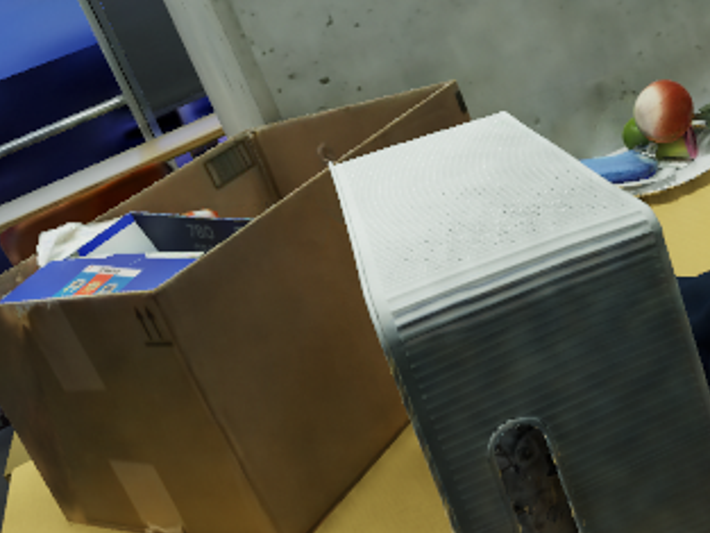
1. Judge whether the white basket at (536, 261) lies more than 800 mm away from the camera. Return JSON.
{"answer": false}
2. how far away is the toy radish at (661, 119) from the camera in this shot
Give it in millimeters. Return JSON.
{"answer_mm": 1270}
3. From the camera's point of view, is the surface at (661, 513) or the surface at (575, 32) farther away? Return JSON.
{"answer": "surface at (575, 32)"}
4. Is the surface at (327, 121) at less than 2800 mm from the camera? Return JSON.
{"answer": true}
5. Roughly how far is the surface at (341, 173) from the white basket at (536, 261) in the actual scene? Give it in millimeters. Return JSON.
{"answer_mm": 318}
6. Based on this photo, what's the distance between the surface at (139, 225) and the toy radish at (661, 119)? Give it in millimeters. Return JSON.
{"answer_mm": 683}
